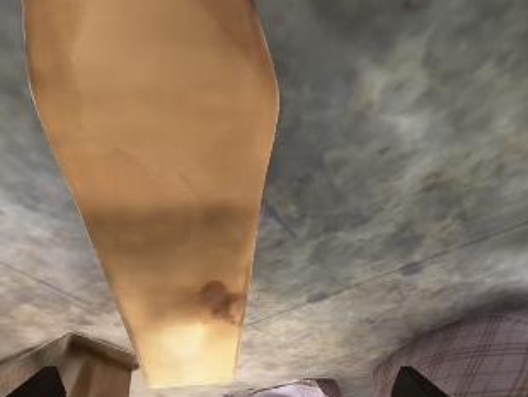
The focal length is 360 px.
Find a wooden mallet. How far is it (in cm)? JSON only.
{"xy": [135, 115], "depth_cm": 7.8}
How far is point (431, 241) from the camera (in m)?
0.223
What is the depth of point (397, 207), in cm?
19.8
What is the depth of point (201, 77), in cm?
7.5
